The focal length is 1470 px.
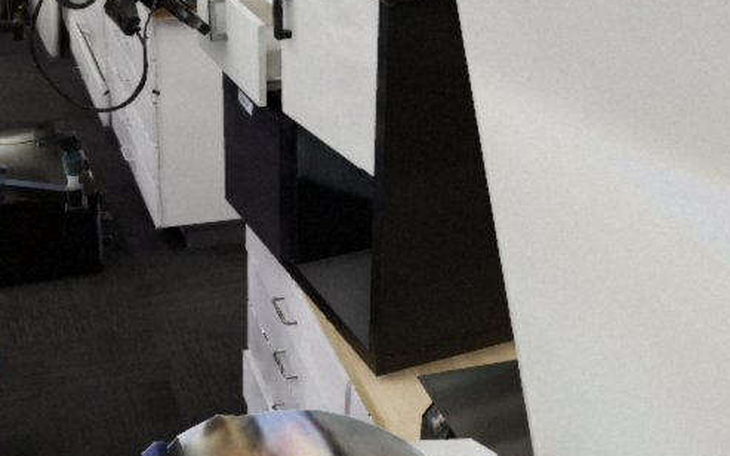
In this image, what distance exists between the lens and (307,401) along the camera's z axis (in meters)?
3.08

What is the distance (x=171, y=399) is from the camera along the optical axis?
13.320ft

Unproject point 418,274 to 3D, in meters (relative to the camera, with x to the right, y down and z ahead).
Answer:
(0.095, 0.083, 2.628)

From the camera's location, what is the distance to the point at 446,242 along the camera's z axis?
2.62 metres

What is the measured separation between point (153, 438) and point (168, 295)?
72.6 cm

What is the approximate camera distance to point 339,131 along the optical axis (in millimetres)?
2605

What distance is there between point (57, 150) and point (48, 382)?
90.6cm

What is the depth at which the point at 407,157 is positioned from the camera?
2.50 metres

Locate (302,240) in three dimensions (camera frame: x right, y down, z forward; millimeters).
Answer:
(-125, 25, 2946)

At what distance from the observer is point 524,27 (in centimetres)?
182.4

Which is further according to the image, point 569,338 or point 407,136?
point 407,136

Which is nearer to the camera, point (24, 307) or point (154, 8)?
point (154, 8)

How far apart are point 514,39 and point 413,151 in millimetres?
656

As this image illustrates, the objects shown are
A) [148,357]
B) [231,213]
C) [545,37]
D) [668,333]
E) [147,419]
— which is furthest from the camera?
[231,213]

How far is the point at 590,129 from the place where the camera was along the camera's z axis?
1684mm

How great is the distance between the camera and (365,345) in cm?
271.8

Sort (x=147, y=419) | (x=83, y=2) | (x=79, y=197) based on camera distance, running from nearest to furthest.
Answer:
1. (x=79, y=197)
2. (x=83, y=2)
3. (x=147, y=419)

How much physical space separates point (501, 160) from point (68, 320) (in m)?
2.68

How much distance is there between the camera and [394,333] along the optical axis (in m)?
2.67

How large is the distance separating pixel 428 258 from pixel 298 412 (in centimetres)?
104.1

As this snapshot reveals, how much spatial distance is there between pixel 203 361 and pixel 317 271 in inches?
53.76

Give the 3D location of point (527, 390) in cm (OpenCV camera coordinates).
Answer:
(21.6, 21.5, 194.4)

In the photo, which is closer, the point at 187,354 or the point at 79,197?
the point at 79,197
